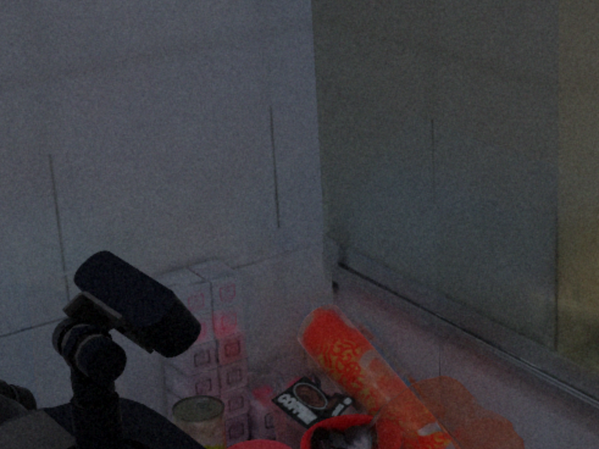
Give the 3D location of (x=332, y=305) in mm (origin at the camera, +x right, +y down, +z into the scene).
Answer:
(58, 142, 2745)

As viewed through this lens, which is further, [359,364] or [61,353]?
[359,364]

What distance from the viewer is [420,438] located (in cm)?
256.1

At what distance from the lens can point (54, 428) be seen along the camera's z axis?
1476 mm

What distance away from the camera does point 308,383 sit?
2673 mm

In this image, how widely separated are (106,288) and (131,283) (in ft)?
0.091

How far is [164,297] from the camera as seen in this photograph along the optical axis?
4.363 ft

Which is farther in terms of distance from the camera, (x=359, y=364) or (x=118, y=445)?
(x=359, y=364)

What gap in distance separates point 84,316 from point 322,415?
1.233 m

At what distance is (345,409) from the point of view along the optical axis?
2601 mm

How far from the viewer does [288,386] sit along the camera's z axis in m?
2.733

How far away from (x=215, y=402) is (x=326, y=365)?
0.901 ft

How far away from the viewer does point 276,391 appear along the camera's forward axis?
2745 mm

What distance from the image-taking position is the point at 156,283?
1.350 m

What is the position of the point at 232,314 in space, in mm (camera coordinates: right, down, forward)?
(-111, 149, 2608)

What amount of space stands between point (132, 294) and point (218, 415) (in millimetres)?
1123
